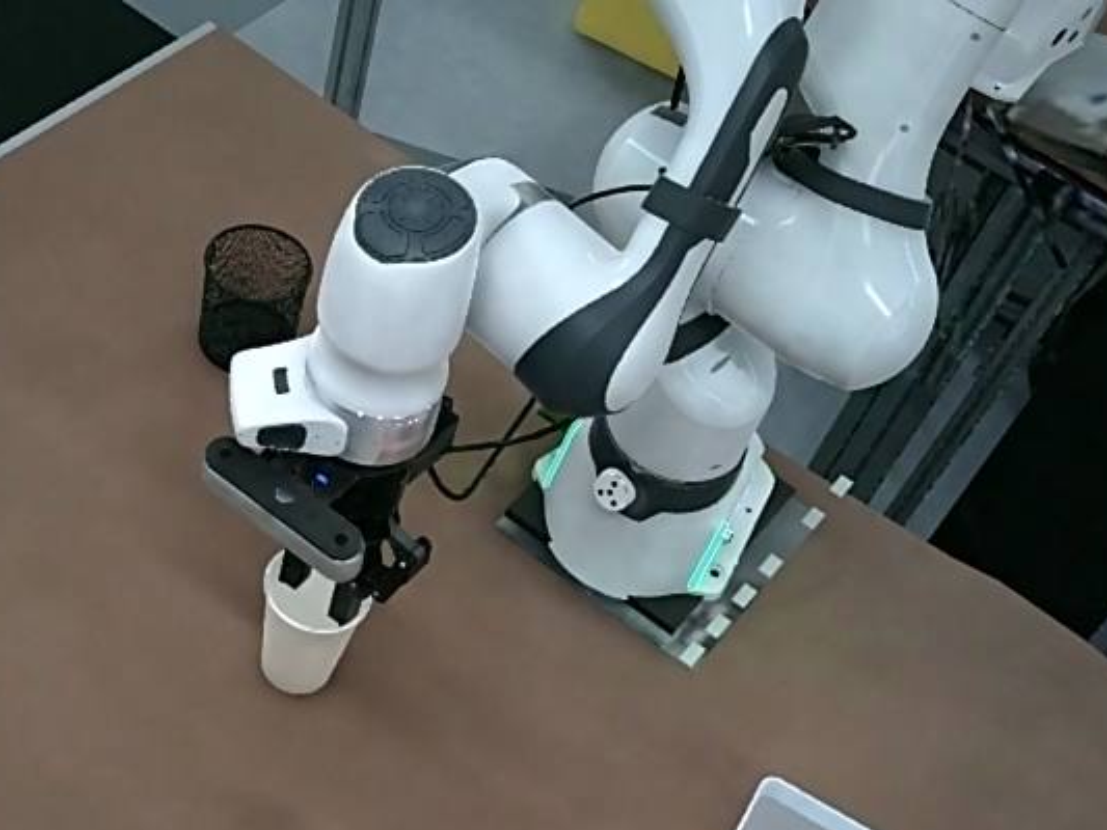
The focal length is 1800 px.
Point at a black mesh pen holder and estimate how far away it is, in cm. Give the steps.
Pixel: (225, 326)
Endpoints: (203, 295), (303, 303)
Apparent span = √((303 - 203)² + (303 - 295)²) = 100 px
Physical span ≈ 8.2 cm
Depth = focal length · physical span / apparent span = 1800 · 8.2 / 100 = 147.6 cm
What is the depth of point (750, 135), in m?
1.014
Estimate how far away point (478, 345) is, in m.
1.603
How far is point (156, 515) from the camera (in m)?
1.431
